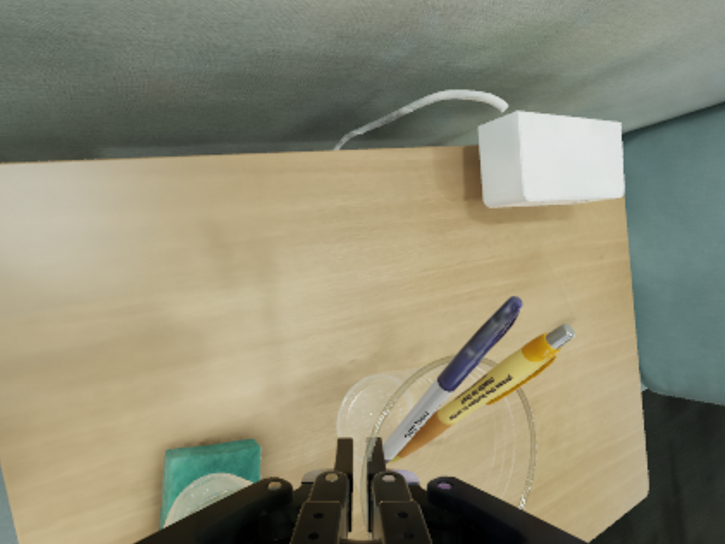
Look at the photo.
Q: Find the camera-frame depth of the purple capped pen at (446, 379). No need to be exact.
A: The purple capped pen at (446, 379) appears at a camera distance of 0.18 m.
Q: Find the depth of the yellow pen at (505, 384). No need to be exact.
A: The yellow pen at (505, 384) appears at a camera distance of 0.19 m.
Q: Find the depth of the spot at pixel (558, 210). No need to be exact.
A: The spot at pixel (558, 210) appears at a camera distance of 0.48 m.
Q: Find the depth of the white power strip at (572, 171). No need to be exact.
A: The white power strip at (572, 171) appears at a camera distance of 0.36 m.
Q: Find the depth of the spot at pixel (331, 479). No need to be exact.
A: The spot at pixel (331, 479) appears at a camera distance of 0.15 m.
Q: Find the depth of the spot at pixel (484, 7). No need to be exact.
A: The spot at pixel (484, 7) appears at a camera distance of 0.34 m.
